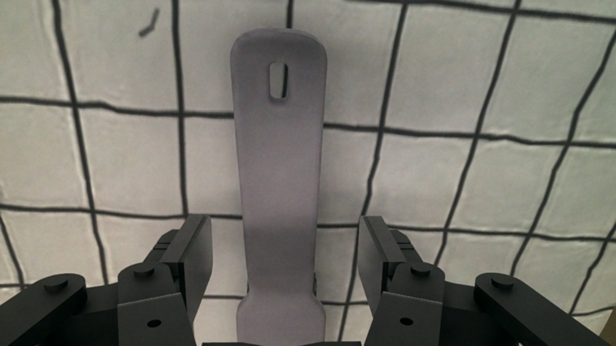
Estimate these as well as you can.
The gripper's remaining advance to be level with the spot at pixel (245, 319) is 0.016 m.
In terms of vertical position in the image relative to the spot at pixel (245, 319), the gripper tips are further up.
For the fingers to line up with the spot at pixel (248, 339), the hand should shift 0.016 m to the left.
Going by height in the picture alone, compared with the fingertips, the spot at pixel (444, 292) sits lower.
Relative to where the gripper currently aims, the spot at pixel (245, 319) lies 0.017 m to the left and 0.039 m down.
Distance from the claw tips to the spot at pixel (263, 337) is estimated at 0.052 m.
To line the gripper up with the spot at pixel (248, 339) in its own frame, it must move 0.049 m down.
